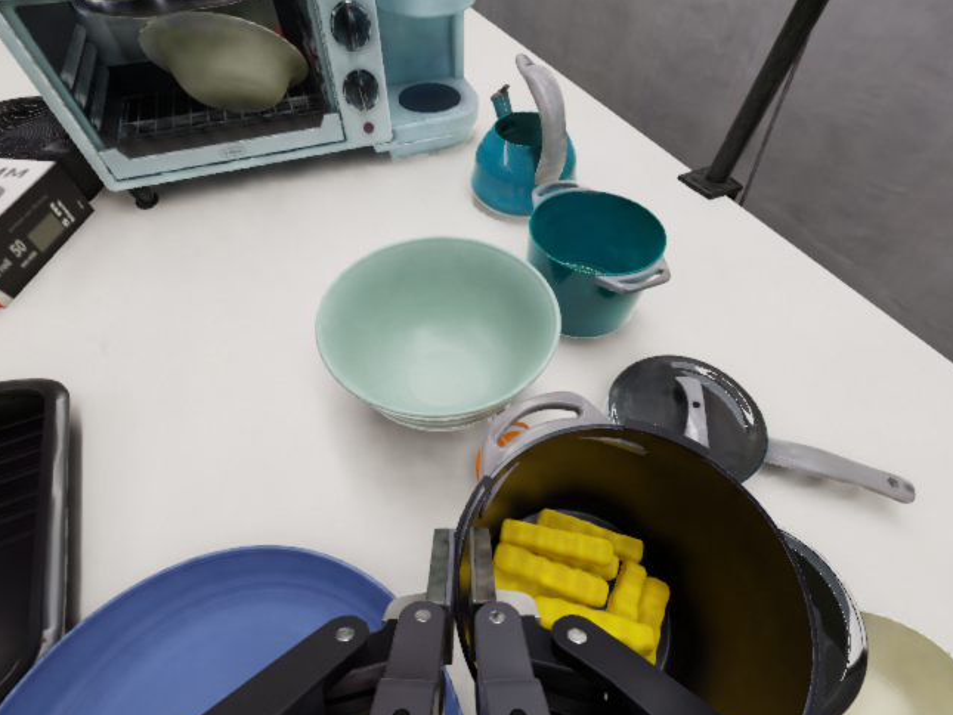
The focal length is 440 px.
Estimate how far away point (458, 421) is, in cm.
29.0
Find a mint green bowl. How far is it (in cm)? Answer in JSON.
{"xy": [427, 297], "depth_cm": 37.7}
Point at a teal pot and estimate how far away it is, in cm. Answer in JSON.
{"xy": [576, 225], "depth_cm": 42.1}
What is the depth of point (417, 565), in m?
0.296
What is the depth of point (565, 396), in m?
0.179
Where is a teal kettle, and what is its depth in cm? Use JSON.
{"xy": [513, 178], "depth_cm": 46.4}
